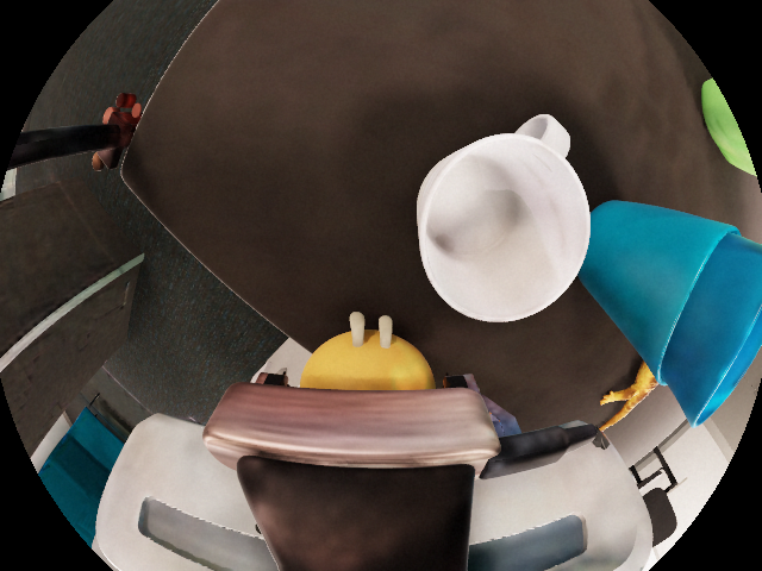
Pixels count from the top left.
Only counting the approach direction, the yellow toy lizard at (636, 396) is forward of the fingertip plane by 0.9 centimetres.
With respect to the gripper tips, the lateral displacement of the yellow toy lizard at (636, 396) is 27.1 centimetres right.
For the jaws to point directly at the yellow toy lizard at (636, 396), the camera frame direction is down.
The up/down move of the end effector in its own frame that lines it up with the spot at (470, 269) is 5.8 centimetres up.
